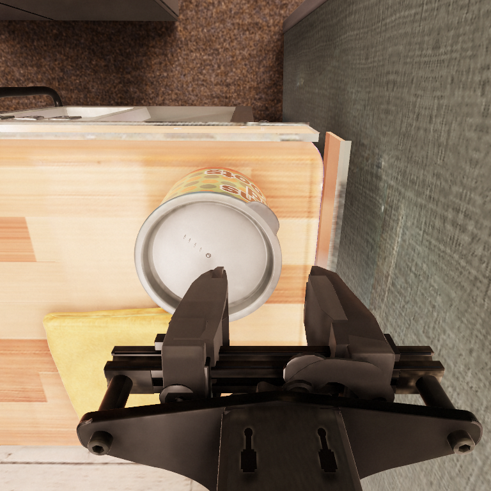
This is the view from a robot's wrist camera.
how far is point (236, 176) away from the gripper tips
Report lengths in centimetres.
7.0 centimeters

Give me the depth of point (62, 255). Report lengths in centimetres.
22.2 centimeters

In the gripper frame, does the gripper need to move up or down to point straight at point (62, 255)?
down

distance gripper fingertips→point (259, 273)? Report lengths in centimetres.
2.3 centimeters

